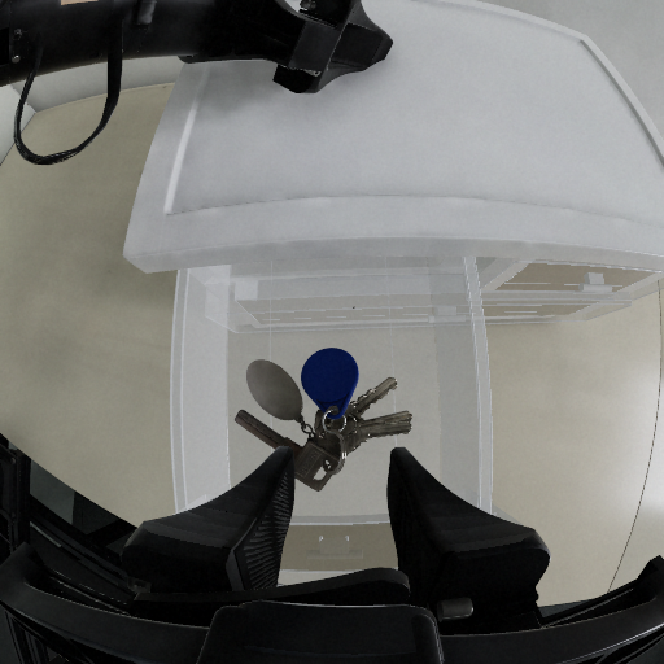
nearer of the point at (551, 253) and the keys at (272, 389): point at (551, 253)
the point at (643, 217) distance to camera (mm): 122
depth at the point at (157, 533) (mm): 48
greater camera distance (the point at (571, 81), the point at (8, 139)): point at (8, 139)
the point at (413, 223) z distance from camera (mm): 120
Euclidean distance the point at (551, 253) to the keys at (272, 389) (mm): 160
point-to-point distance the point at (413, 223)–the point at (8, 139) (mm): 1021
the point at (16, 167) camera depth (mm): 455
